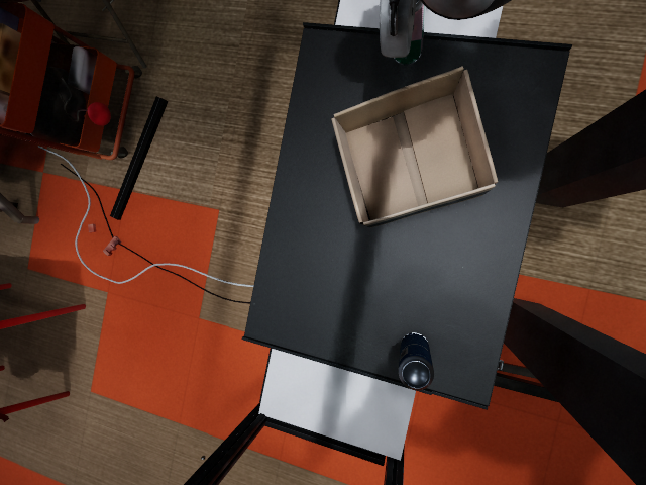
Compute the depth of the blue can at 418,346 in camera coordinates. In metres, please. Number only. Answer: 0.53
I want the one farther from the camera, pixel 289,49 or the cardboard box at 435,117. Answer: pixel 289,49
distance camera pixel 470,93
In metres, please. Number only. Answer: 0.49
